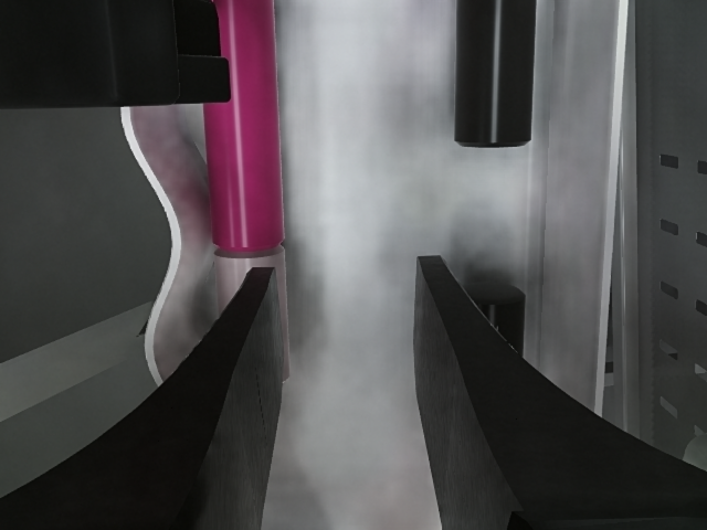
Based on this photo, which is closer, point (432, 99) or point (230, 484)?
point (230, 484)

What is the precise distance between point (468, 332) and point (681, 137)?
0.350m

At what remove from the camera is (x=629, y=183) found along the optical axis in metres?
0.452

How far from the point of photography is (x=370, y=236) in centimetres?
15.6

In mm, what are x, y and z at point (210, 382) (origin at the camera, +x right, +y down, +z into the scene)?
(-18, 15, 89)

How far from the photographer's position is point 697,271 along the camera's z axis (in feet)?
1.287

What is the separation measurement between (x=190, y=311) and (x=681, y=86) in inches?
13.17

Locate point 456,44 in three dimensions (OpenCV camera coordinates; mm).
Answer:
(20, -44, 138)

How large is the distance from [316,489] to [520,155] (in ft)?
0.306

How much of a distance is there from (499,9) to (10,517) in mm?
114

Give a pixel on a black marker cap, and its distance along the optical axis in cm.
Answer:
(481, 87), 13.5 cm

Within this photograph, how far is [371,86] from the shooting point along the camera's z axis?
0.148 m

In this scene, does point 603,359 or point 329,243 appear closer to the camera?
point 603,359

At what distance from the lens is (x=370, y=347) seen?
0.162 m

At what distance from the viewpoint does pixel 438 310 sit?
0.102m

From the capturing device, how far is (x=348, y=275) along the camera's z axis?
0.158m

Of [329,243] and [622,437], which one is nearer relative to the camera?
[622,437]

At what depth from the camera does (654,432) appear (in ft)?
1.552
